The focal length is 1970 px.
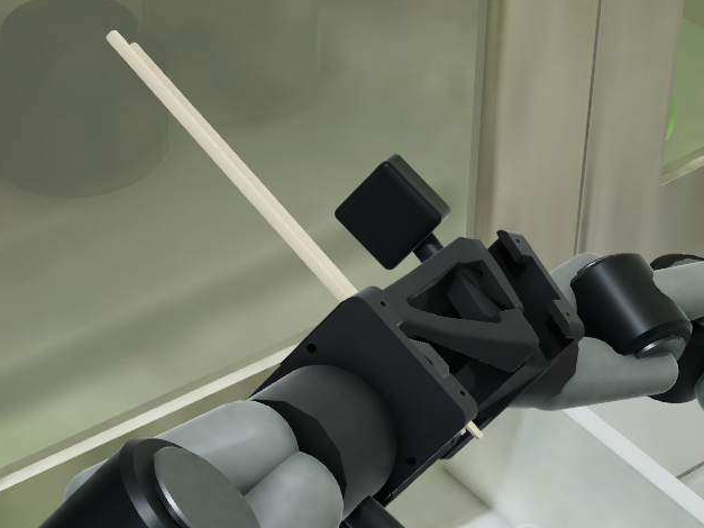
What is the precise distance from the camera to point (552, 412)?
4.958ft

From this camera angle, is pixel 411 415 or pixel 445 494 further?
pixel 445 494

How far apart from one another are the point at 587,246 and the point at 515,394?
21.36 inches

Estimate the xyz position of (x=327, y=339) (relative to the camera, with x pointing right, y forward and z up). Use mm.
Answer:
(-9, 746, -29)

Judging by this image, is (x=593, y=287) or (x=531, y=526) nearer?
(x=593, y=287)

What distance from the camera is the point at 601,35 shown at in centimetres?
134.3

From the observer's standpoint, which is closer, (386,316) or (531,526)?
(386,316)

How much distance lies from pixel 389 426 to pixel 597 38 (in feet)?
2.163

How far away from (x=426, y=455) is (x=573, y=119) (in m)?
0.666

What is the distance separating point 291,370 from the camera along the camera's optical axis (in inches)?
29.74

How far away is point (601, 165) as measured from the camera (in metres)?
1.416

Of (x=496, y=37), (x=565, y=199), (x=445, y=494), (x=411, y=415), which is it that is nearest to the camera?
(x=411, y=415)

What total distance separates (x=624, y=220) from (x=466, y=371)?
0.575 metres

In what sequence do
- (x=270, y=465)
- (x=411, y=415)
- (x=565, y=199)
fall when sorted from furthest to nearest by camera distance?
1. (x=565, y=199)
2. (x=411, y=415)
3. (x=270, y=465)

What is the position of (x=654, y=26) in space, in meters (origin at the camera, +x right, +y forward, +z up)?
(0.211, 1.375, 0.166)

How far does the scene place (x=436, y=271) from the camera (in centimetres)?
89.6

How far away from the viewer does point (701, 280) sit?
1.016 metres

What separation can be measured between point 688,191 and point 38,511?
568 mm

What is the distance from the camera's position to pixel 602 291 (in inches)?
39.07

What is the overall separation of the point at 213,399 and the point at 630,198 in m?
0.371

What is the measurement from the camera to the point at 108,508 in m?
0.596

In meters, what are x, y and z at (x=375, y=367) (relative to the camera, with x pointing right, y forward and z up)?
(0.009, 0.740, -0.039)

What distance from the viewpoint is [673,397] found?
1.056m
